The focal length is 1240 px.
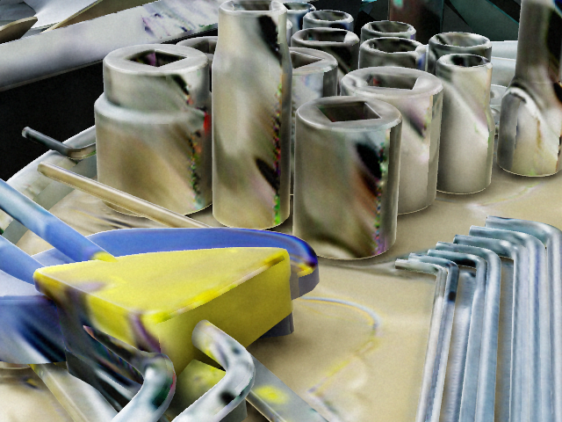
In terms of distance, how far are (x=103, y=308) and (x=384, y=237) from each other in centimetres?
10.6

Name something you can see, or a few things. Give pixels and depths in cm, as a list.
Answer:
- long screwdriver rods (26,212): 28.2 cm
- socket extension (528,107): 38.4 cm

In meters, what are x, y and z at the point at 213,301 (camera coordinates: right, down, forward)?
(-0.014, 0.019, 0.260)

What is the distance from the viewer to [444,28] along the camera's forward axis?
133.9 centimetres

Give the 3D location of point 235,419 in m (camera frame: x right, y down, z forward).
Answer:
(-0.009, 0.043, 0.255)

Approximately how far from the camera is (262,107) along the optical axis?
0.337m

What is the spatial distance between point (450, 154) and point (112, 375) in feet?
0.498

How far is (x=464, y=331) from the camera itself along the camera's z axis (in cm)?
30.2

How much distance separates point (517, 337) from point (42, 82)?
202 mm

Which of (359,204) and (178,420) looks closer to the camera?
(178,420)

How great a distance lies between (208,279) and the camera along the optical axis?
0.867ft

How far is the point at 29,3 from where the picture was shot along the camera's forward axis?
1.041 m

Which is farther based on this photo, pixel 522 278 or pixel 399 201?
pixel 399 201

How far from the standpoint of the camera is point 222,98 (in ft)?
1.112

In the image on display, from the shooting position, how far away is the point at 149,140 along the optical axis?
0.349 metres

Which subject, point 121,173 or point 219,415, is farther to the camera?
point 121,173

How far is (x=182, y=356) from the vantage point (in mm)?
256
